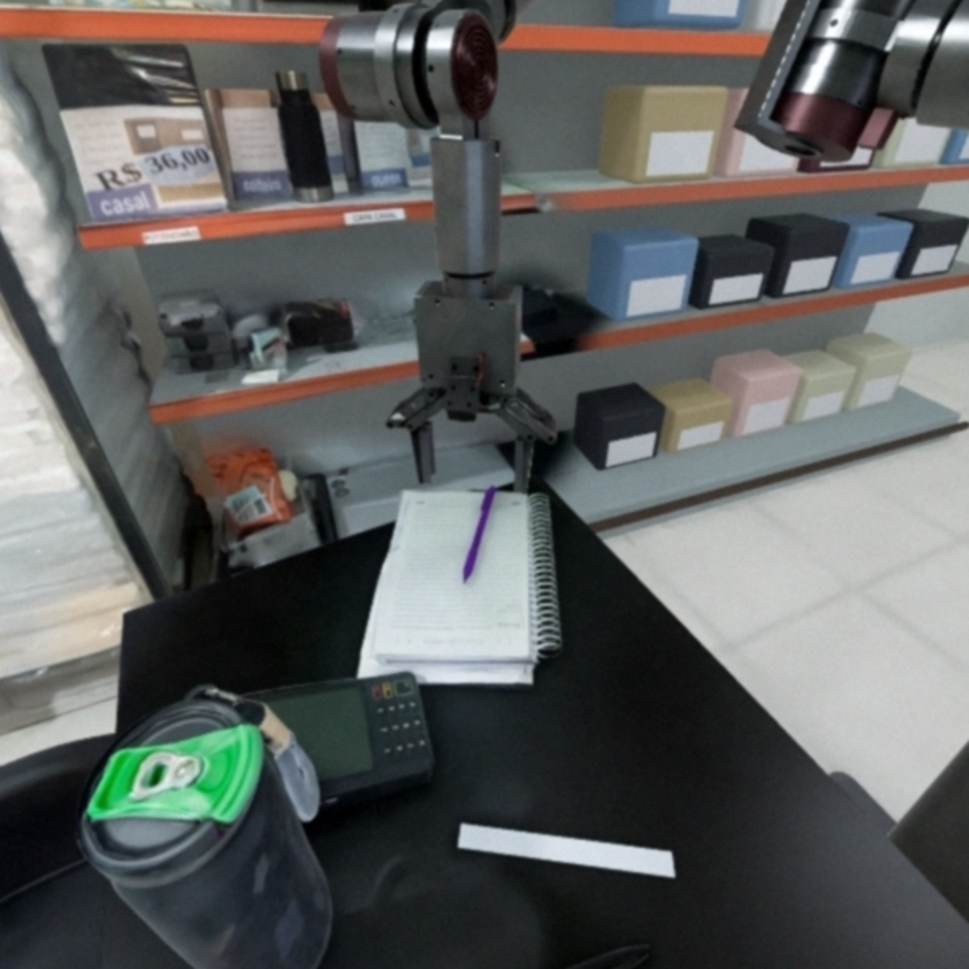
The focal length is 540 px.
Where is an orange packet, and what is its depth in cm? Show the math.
Position in the image: (249, 504)
Opposite edges: (226, 495), (280, 479)
Span in the image = √((280 − 226)² + (495 − 479)²) = 56 px
Real span ≈ 13.9 cm
Distance from the camera = focal length × real span ÷ span in the image = 540 × 13.9 ÷ 56 = 134.0 cm
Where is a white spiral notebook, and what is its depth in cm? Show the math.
Position in the image: (401, 624)
Opposite edges: (378, 583), (556, 592)
Span in the image = √((556 − 378)² + (592 − 583)²) = 178 px
Real span ≈ 17.0 cm
Distance from the camera = focal length × real span ÷ span in the image = 540 × 17.0 ÷ 178 = 51.6 cm
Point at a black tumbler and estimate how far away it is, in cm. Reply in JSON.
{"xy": [275, 911], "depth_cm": 25.4}
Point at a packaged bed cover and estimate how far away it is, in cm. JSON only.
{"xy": [136, 131], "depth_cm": 88.4}
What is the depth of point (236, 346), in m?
1.331
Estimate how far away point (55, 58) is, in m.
0.813
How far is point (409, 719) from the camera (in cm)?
39.9
